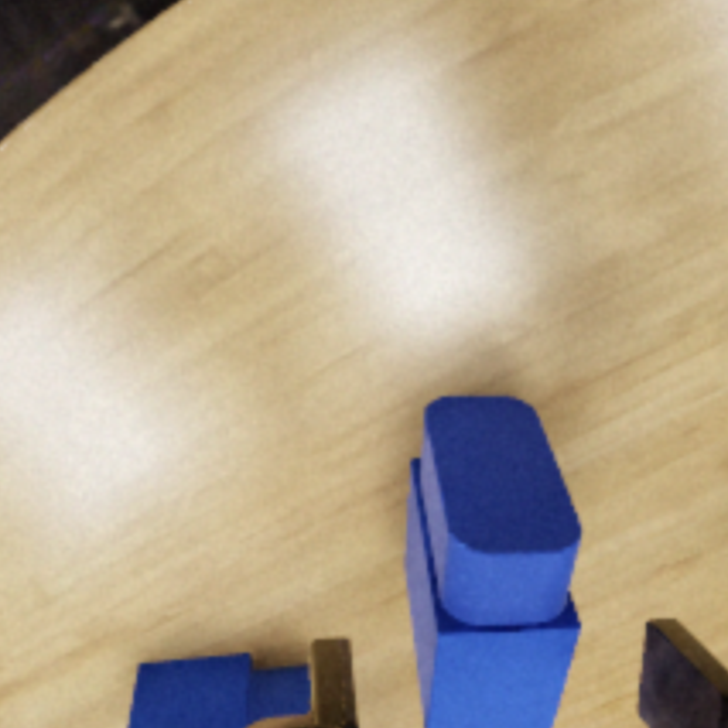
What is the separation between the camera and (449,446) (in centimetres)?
18.7

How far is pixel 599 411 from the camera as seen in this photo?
0.213 metres

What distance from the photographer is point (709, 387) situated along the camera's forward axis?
0.211 metres

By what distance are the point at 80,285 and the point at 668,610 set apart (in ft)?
0.673

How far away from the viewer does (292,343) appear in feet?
0.656

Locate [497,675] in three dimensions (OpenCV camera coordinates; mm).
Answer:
(29, 67, 169)

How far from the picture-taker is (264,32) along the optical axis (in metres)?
0.164

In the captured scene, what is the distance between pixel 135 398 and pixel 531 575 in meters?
0.108

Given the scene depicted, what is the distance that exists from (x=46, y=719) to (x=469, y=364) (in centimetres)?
20.0

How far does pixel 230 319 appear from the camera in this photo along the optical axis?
0.196 meters

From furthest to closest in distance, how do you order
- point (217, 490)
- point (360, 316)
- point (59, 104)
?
point (217, 490)
point (360, 316)
point (59, 104)

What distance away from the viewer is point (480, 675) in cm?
16.9

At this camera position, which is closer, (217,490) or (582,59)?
(582,59)

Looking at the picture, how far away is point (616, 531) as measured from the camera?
0.234 meters

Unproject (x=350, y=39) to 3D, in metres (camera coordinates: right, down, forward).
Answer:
(-0.003, -0.069, 0.166)

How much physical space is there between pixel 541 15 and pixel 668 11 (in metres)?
0.028

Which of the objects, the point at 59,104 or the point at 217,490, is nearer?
the point at 59,104
